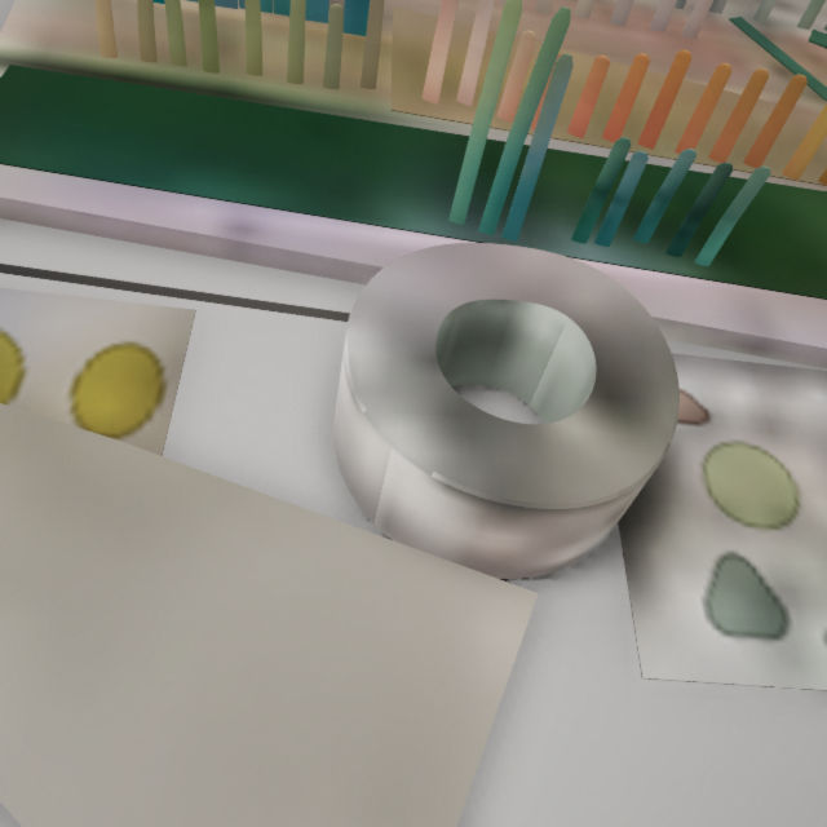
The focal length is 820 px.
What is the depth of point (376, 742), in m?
0.133
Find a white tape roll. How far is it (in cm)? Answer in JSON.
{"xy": [570, 332], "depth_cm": 16.7}
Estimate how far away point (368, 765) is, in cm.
13.1
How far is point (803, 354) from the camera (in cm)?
20.8
